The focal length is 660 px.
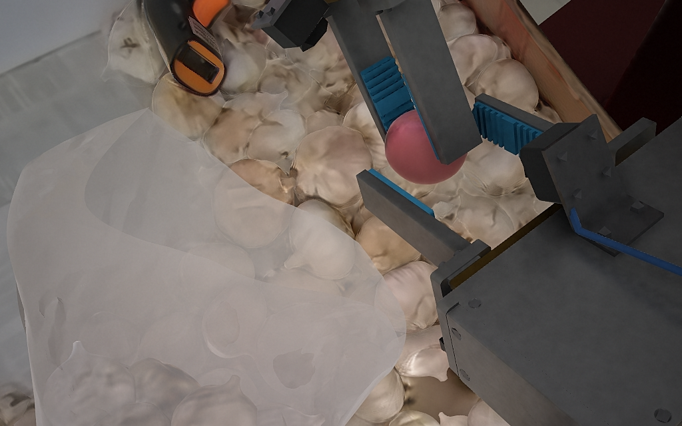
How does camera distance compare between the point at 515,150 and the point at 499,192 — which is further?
the point at 499,192

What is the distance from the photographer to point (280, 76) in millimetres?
552

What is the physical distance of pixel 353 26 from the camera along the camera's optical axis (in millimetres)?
337

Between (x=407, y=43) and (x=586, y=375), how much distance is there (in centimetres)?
15.9

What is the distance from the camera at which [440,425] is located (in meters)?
0.479

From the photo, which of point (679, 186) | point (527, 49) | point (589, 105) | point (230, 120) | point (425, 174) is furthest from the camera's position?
point (230, 120)

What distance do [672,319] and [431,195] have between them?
0.337m

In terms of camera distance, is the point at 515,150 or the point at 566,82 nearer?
the point at 515,150

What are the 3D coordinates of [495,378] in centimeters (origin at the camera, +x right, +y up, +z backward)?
(5.4, -5.8, -23.0)

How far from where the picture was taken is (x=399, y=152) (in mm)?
324

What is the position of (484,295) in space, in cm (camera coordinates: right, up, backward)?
(5.2, -3.0, -23.6)

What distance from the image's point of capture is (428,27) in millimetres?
293

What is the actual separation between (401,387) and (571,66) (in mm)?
788

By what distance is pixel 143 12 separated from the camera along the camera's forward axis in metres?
0.538

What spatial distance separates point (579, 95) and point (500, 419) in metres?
0.230

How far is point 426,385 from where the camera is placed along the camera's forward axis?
503 millimetres

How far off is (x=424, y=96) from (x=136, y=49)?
1.092 ft

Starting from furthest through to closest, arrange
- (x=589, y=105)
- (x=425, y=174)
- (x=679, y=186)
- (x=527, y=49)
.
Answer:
(x=527, y=49) → (x=589, y=105) → (x=425, y=174) → (x=679, y=186)

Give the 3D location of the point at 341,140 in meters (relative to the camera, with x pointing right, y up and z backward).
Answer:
(0.000, 0.054, -0.488)

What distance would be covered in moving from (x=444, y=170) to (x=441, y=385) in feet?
0.766

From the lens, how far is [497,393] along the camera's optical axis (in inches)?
9.29

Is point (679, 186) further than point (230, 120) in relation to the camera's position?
No

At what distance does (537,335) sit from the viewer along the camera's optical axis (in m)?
0.219
